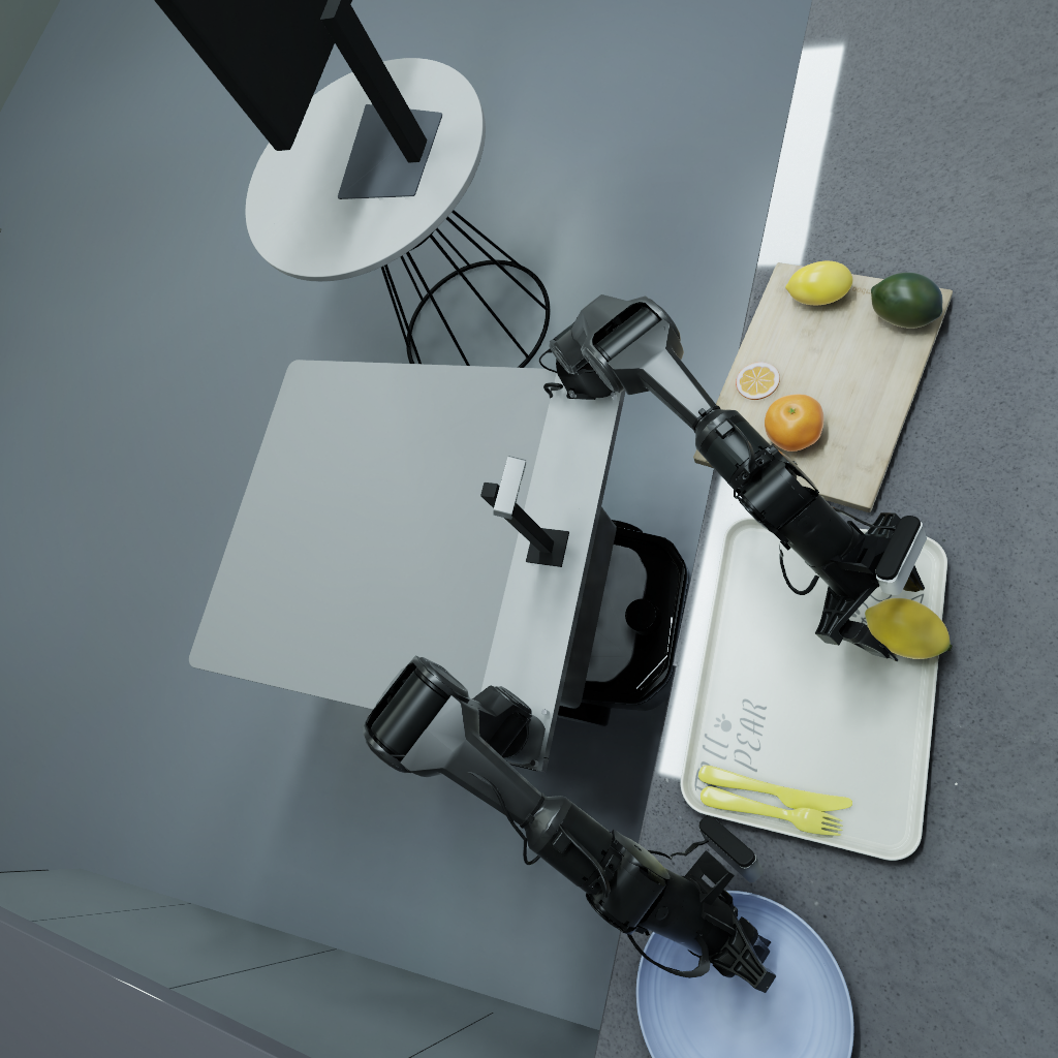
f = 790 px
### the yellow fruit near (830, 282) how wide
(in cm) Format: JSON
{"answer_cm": 5.5}

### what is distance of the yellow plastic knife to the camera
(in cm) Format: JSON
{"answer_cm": 92.8}

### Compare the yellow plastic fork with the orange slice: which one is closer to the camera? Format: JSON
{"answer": "yellow plastic fork"}

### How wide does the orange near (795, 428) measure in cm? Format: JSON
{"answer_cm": 7.0}

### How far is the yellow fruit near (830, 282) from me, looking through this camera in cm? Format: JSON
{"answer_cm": 103.8}

